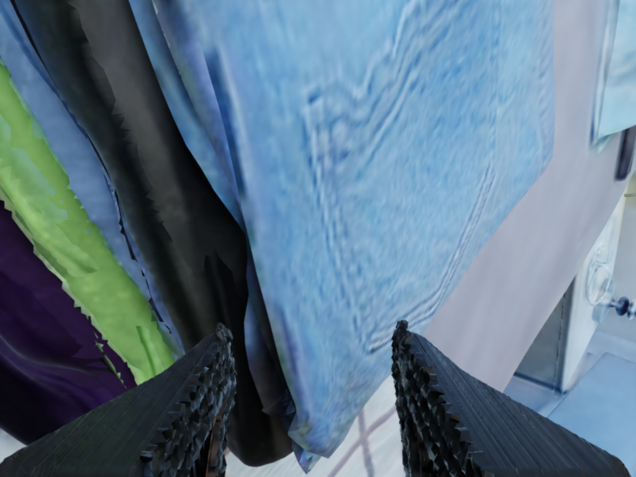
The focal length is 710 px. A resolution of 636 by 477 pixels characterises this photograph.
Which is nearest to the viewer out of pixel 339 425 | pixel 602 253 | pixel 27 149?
pixel 27 149

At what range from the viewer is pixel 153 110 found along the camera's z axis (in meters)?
0.196

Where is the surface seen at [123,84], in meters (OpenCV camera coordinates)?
(-0.051, -0.041, 0.187)

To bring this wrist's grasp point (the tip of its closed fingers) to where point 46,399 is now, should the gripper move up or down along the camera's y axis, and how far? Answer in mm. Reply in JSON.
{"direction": "down", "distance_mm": 47}

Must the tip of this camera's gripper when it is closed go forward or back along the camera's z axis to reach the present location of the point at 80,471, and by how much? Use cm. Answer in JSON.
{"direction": "back", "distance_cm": 7.8}

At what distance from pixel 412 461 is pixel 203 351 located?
4.9 centimetres

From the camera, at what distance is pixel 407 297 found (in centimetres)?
31.2

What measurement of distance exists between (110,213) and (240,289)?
5.2 cm

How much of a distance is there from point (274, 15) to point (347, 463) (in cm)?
60.5

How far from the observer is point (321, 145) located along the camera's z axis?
0.216 metres

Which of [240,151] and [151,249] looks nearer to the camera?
[240,151]

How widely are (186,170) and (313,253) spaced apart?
0.178 feet

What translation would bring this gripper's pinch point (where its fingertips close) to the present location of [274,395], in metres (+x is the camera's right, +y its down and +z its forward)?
(-0.015, 0.031, 0.093)

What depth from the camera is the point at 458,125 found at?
11.97 inches

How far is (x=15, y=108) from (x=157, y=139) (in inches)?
1.82

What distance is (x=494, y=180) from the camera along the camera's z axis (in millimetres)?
357

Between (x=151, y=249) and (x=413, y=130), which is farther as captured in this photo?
(x=413, y=130)

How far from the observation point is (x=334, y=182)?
0.231 m

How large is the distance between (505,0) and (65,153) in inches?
7.39

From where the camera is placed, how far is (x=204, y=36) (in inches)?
6.90

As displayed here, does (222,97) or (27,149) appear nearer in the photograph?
(222,97)

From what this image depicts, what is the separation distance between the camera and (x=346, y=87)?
211 mm

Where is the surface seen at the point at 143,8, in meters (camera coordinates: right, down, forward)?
(-0.043, -0.056, 0.174)

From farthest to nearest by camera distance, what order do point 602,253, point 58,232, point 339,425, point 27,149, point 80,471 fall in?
point 602,253 → point 339,425 → point 58,232 → point 27,149 → point 80,471

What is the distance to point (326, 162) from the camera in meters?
0.222

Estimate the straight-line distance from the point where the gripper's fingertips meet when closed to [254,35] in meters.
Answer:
0.081

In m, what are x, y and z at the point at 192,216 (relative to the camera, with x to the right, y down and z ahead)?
(-0.039, -0.007, 0.221)
